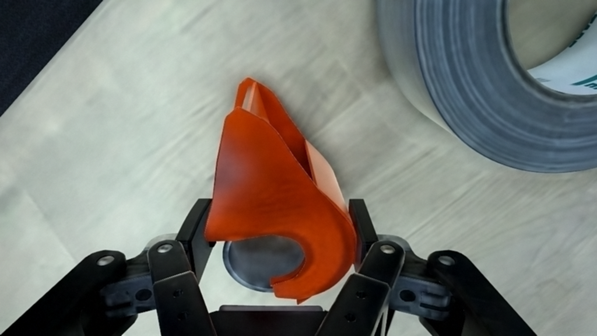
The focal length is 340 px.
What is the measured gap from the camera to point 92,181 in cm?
18.1

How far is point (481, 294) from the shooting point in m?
0.10

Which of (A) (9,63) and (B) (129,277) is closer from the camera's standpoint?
(B) (129,277)

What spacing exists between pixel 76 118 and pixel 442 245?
22.0 cm

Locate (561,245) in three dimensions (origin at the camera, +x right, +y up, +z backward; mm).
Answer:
(171, -51, -219)

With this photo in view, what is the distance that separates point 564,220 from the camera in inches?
8.28

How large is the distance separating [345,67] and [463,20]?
6.1 centimetres

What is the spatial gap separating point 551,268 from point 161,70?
10.62 inches

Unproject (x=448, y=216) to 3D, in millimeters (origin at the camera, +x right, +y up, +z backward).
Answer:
(91, -29, -204)

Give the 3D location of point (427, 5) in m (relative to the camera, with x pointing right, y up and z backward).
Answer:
(0.041, 0.052, -0.108)

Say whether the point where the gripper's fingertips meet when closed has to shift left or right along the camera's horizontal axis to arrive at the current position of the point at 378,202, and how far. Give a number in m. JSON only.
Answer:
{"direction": "right", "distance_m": 0.054}

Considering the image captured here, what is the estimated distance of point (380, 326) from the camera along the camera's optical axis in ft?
0.32

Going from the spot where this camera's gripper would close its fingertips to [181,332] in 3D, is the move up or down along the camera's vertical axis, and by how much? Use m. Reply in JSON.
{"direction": "down", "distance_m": 0.018}

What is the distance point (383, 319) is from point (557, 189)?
169 mm

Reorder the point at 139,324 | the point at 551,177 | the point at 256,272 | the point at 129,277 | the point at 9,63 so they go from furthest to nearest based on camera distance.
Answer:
the point at 9,63 > the point at 139,324 > the point at 551,177 > the point at 256,272 > the point at 129,277

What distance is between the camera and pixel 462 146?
18.5cm

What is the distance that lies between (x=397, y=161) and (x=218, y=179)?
0.11m

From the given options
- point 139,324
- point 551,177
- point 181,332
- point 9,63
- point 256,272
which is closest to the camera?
point 181,332

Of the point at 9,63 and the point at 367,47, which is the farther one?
the point at 9,63

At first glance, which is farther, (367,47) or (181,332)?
(367,47)

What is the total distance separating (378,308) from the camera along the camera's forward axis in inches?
3.48

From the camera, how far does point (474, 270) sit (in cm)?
10.8

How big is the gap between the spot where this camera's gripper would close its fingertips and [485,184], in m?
0.12

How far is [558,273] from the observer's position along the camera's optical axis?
0.23 meters

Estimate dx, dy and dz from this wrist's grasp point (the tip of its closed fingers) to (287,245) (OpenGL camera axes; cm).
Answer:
(0.1, -1.9, -0.5)

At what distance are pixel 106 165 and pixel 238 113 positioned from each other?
10.7 cm

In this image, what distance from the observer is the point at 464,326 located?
98mm
